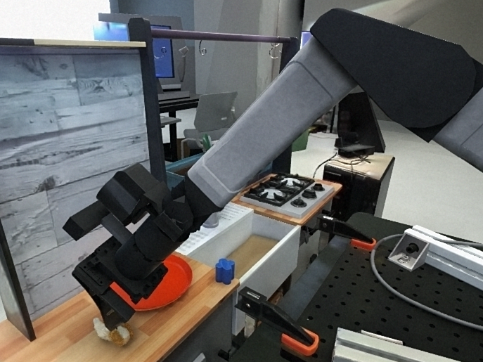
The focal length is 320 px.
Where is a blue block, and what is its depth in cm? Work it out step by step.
Location: (227, 273)
Endpoints: (224, 258), (224, 283)
Size in pixels = 283 - 258 = 25 px
Real size ≈ 5.3 cm
Distance = focal length · real size / size in pixels = 320 · 5.3 / 25 = 67.8 cm
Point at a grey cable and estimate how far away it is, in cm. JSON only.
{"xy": [428, 308], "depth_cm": 41.7}
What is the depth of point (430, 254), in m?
0.52
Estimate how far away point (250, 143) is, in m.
0.32
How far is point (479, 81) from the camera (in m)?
0.24
